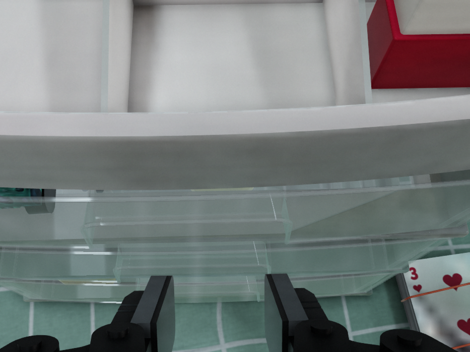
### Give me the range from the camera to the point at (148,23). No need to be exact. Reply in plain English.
Looking through the camera, the point at (148,23) is about 6 inches away.

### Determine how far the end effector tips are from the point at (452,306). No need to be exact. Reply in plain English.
The distance from the fingertips to the point at (452,306) is 7 inches.

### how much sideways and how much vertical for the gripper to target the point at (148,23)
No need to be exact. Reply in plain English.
Getting the TCP in line with the point at (148,23) takes 1 inch to the left and 3 inches up.

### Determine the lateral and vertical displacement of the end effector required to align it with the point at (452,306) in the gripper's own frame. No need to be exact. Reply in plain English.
The alignment correction needed for the point at (452,306) in the tool frame is 5 inches right and 2 inches down.

